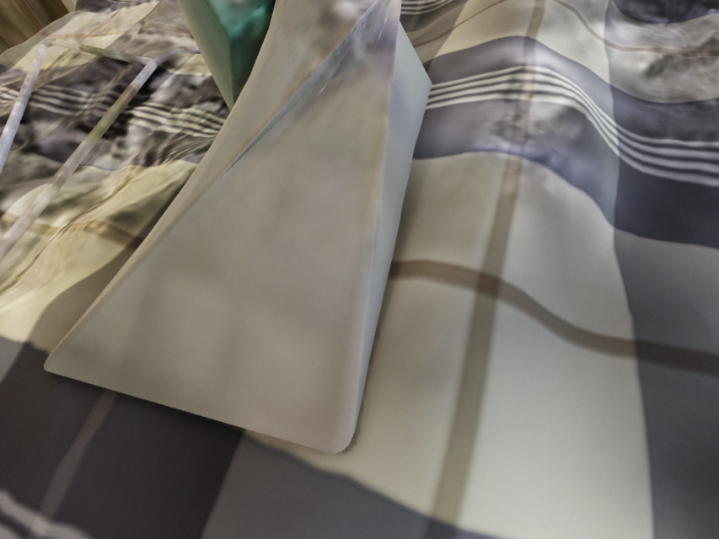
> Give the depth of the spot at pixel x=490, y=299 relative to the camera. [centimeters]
13.0 cm
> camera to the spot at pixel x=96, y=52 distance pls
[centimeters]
40.9 cm
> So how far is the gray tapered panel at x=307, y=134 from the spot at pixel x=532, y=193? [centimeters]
11.2 cm
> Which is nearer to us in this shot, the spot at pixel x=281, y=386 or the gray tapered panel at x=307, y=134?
the spot at pixel x=281, y=386
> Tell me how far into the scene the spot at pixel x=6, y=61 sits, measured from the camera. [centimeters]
48.6 cm
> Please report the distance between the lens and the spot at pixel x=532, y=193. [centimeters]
16.3 cm
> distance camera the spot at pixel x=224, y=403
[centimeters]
12.7 cm
